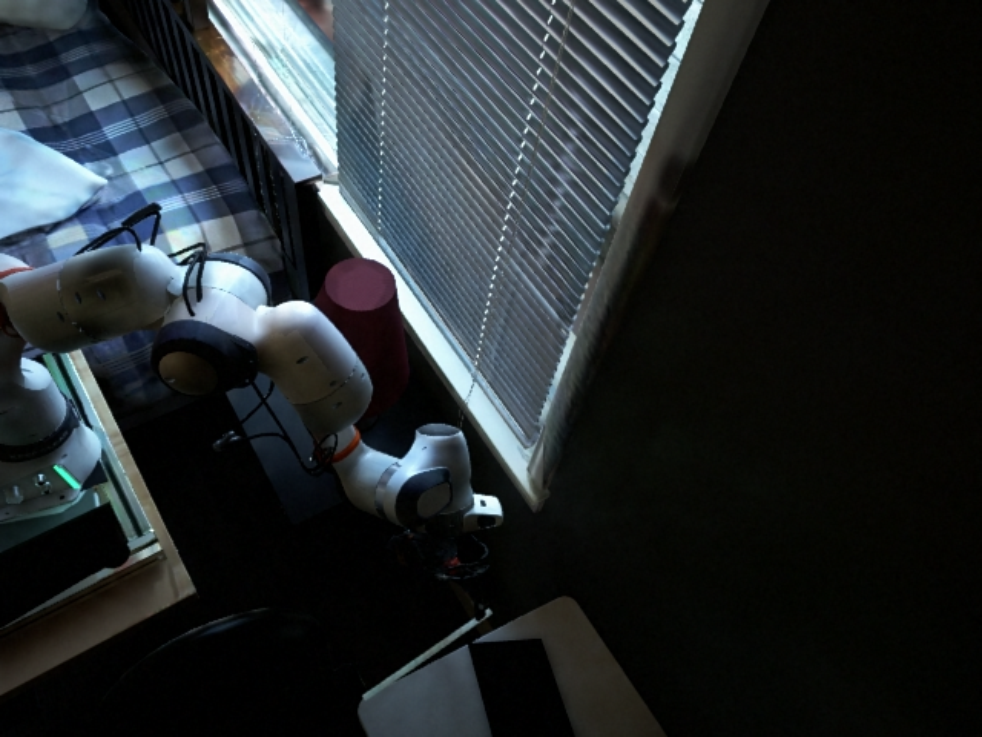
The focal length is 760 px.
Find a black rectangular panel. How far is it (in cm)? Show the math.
Position in the image: (522, 665)
Opposite edges: (483, 700), (555, 681)
Span in pixels = sqrt((555 - 483)^2 + (700 - 681)^2) = 74 px
True span: about 12.7 cm
Distance = focal length * true span / span in pixels = 760 * 12.7 / 74 = 130.4 cm
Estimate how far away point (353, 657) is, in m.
1.913
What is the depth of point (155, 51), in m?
2.334
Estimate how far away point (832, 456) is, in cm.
73.2
